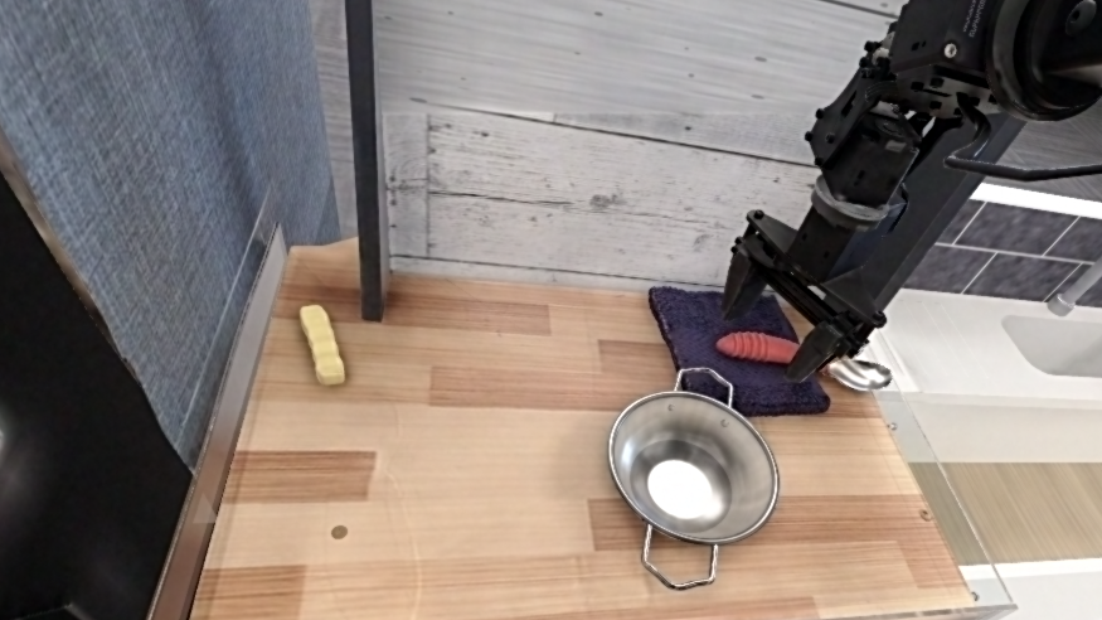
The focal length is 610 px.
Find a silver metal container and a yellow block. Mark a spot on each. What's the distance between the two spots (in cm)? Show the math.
Silver metal container: at (689, 456), depth ≈ 36.8 cm
Yellow block: at (311, 320), depth ≈ 35.2 cm
Difference across the image ≈ 23.2 cm
Depth difference = 36.8 - 35.2 = 1.6 cm
Straight-line distance = sqrt(difference across the image^2 + depth difference^2) = sqrt(23.2^2 + 1.6^2) = 23.3 cm
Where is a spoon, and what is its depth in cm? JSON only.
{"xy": [772, 352], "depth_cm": 41.5}
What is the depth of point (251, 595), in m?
0.265
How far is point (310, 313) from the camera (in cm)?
35.5
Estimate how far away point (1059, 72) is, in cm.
18.2
